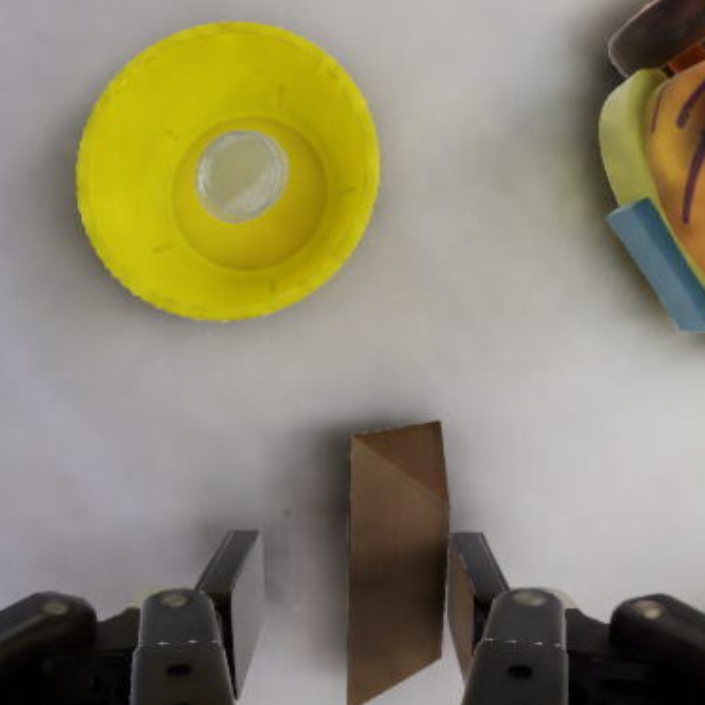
Query: How wide does the hand have to open to take the flat clear glass drop? Tell me briefly.
Result: roughly 0.7 inches
Query: what is distance between the flat clear glass drop at (253, 182) and the yellow cup at (289, 264)
Answer in a sentence.
Result: It comes to 0.9 inches.
